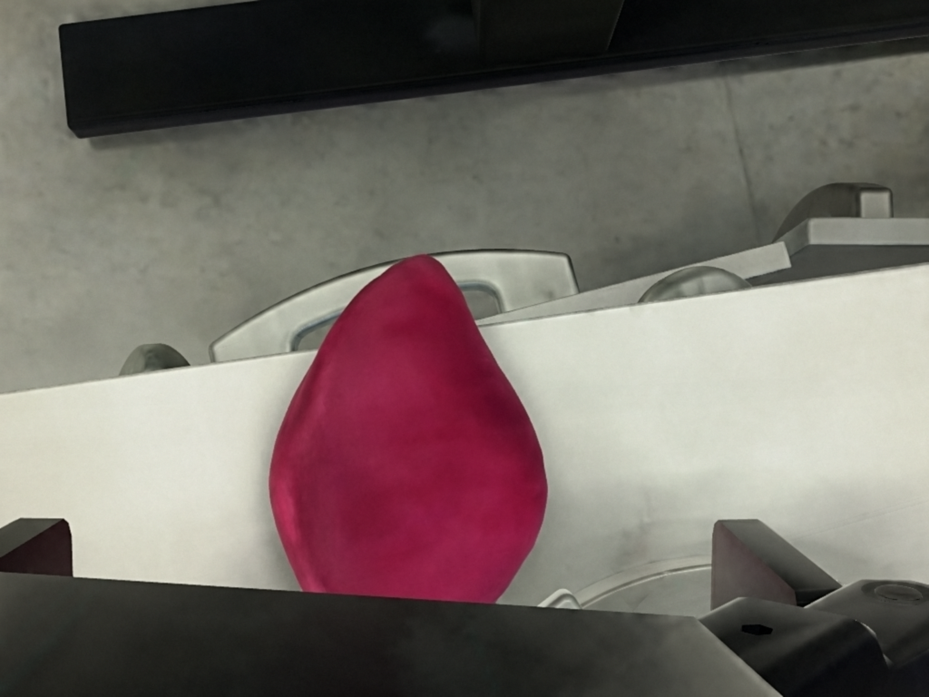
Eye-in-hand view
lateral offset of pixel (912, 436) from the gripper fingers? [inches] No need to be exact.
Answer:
right by 4
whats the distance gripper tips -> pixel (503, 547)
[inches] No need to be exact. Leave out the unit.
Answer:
2
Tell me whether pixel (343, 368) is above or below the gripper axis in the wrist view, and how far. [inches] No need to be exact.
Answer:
up by 1
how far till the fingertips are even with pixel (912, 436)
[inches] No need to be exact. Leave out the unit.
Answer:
4
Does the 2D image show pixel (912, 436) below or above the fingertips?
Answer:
above
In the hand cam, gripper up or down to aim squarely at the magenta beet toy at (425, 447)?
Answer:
up
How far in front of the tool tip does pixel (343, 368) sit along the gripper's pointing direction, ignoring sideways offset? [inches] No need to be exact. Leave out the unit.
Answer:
2
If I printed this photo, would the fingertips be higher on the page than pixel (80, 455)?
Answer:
no
